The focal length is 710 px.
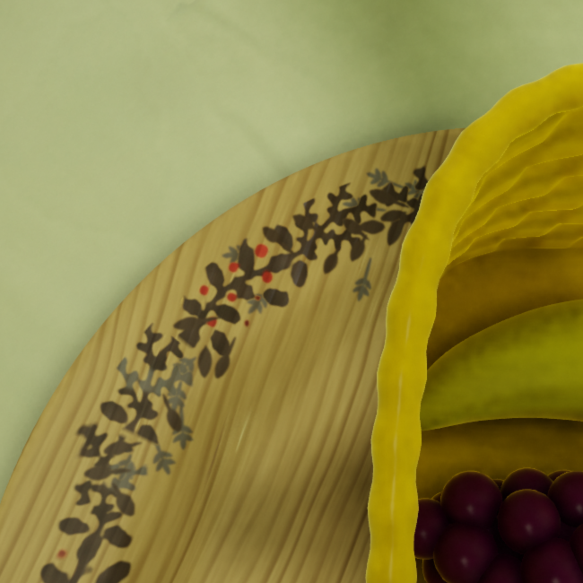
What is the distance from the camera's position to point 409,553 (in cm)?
9.1

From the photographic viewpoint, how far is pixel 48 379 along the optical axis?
22.2 centimetres

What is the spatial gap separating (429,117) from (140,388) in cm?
12.6

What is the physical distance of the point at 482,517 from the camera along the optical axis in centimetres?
16.1

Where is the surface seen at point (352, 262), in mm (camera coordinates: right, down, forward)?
(19, -9, 215)

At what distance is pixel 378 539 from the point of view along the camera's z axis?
0.298ft

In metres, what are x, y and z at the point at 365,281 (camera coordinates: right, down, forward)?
(0.023, -0.003, 0.216)

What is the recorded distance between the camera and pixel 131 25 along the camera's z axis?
0.778ft

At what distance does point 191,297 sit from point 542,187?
4.31 inches

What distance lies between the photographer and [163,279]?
21.3cm

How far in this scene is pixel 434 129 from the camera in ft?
0.773

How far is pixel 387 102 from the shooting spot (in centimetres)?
23.6

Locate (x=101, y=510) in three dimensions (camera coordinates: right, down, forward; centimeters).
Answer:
(-5.0, 5.9, 20.4)

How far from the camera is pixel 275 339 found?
0.213 metres

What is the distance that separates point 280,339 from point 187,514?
5.6 cm

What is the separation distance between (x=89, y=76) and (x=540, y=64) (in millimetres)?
150
